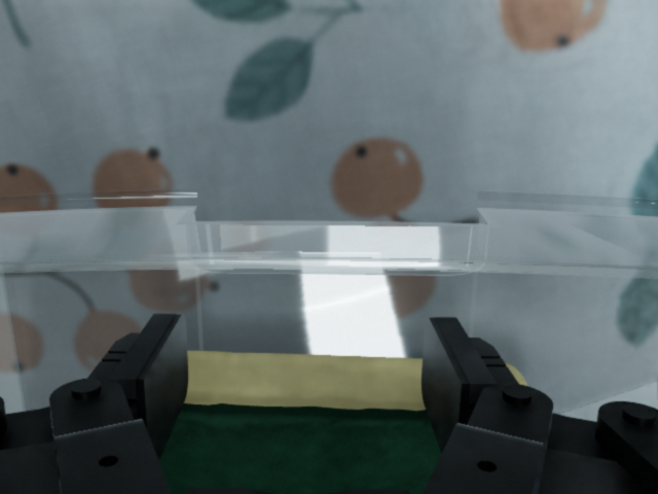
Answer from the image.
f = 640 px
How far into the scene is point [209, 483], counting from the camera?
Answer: 16 centimeters
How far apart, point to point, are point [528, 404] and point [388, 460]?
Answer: 5 centimeters
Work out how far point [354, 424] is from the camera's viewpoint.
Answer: 15 centimeters
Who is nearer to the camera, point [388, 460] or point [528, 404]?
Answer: point [528, 404]
